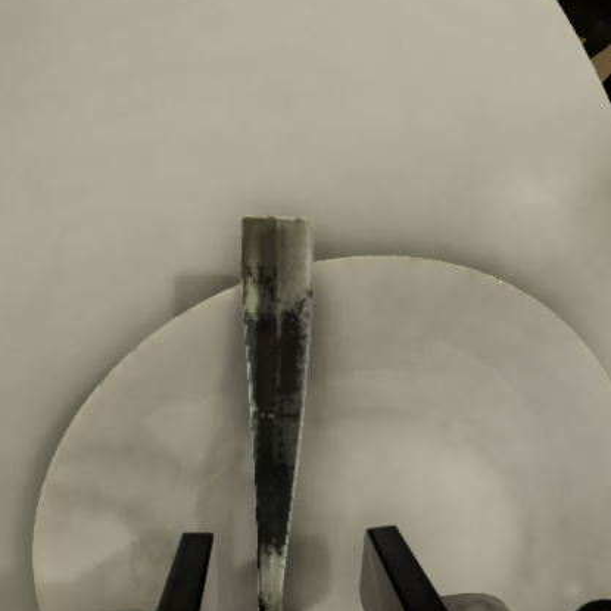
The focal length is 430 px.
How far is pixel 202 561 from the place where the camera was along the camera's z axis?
7.3cm

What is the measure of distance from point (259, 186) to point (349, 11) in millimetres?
81

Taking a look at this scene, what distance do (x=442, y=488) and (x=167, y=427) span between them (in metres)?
0.074

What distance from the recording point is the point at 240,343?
0.097m

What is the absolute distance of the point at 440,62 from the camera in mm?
133

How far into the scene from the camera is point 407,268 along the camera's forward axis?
0.328 feet

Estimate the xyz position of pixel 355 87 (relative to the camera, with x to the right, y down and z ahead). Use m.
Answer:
(0.018, -0.070, 0.127)

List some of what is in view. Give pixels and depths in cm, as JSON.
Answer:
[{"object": "silver spoon", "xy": [280, 281], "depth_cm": 9.3}]

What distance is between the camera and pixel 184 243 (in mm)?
113

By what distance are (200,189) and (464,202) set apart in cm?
7.9

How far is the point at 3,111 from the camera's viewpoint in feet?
0.368

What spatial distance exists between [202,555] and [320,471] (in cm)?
3.9

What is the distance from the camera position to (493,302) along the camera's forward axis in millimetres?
103

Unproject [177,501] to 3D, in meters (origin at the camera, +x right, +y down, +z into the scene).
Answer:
(-0.031, 0.050, 0.098)

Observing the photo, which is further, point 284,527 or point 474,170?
point 474,170

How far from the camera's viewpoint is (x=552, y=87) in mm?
139

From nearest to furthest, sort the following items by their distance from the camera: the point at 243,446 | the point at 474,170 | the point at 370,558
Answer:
1. the point at 370,558
2. the point at 243,446
3. the point at 474,170

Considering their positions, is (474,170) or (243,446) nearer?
(243,446)
